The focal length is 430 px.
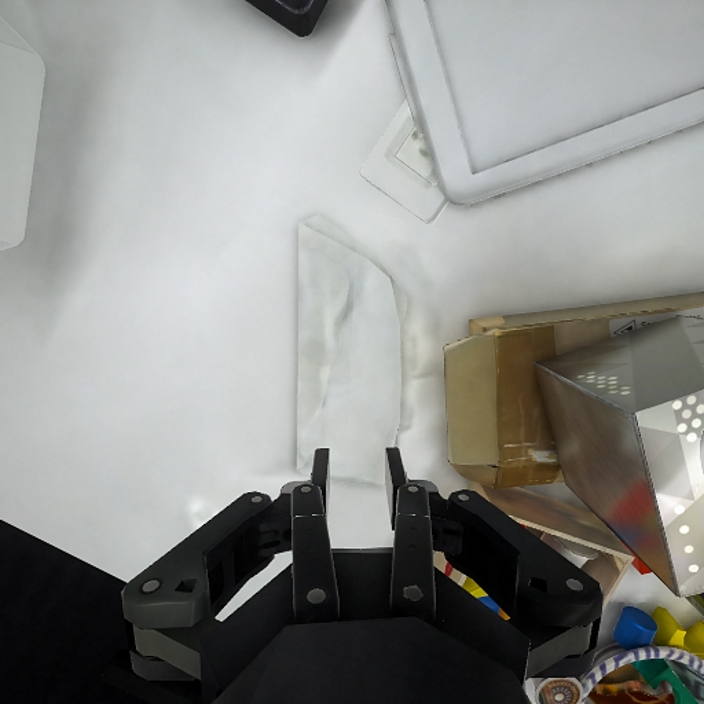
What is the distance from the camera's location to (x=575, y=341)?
333mm

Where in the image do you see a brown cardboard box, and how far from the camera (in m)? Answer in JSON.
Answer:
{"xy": [508, 387], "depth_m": 0.342}

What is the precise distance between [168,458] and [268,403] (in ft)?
0.37

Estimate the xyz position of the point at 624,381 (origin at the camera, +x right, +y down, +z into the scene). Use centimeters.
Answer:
(15.7, 1.7, 25.1)

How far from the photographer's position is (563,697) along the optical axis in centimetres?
42.3

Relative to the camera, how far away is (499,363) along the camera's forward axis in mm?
339

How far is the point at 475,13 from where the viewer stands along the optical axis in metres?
0.32

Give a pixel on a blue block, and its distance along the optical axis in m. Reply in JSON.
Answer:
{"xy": [630, 619], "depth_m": 0.435}

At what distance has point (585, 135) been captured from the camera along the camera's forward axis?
13.23 inches

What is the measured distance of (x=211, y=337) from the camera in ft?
1.26

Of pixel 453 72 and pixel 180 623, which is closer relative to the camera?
pixel 180 623

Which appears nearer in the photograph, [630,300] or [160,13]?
[160,13]

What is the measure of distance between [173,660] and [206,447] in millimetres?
306

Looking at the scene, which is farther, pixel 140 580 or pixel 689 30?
pixel 689 30

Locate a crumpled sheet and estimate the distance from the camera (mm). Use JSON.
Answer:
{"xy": [369, 378], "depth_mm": 389}

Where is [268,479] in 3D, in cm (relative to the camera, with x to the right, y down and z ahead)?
(-8.0, 12.2, 41.8)

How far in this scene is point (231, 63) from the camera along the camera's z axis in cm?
33.3

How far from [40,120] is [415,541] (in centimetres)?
41.4

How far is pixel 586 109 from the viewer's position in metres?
0.34

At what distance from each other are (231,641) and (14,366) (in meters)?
0.40
